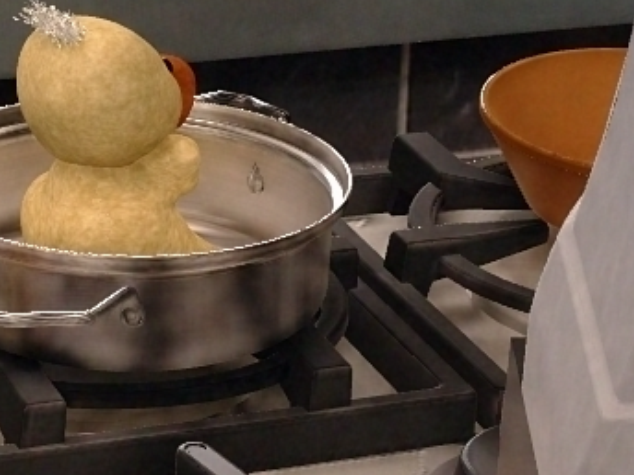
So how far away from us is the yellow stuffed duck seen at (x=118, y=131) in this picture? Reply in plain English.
I'd say 68 centimetres.

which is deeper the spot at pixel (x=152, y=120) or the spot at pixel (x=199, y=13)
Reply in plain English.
I'd go with the spot at pixel (x=199, y=13).

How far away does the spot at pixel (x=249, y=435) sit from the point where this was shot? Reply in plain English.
69 centimetres or so.

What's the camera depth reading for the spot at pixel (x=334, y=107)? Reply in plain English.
Its depth is about 88 centimetres.

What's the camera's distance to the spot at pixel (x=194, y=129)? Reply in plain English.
Depth: 75 centimetres.

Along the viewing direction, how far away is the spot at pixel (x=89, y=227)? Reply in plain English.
Maybe 69 centimetres.

